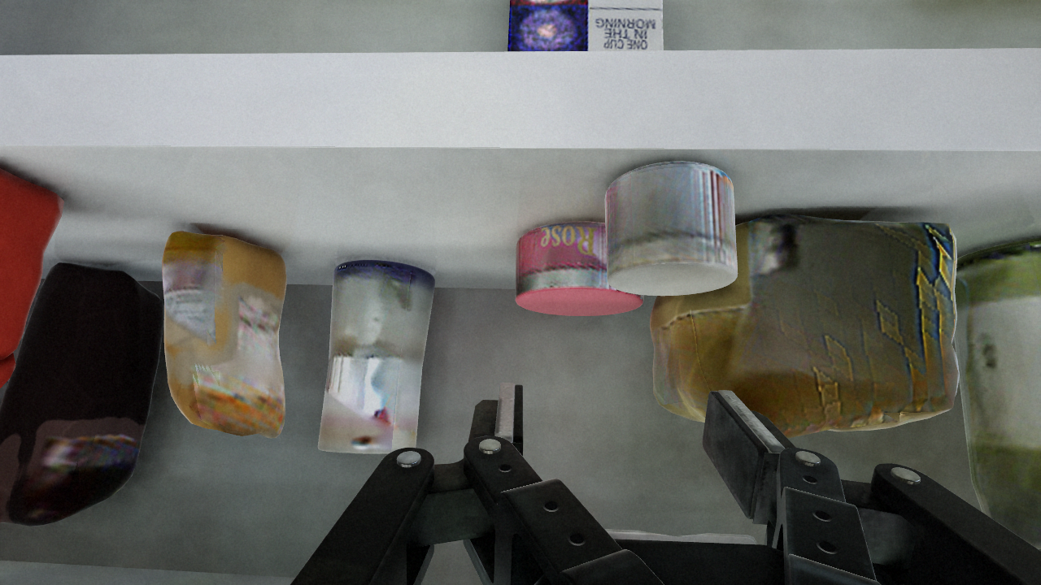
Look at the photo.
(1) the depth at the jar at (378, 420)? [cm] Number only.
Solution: 28.7
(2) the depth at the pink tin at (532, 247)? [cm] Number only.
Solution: 23.9
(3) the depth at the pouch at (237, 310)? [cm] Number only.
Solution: 24.7
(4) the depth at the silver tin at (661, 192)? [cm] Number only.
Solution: 17.2
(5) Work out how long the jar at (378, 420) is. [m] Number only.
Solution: 0.113
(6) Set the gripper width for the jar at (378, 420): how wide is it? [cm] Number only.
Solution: 5.6
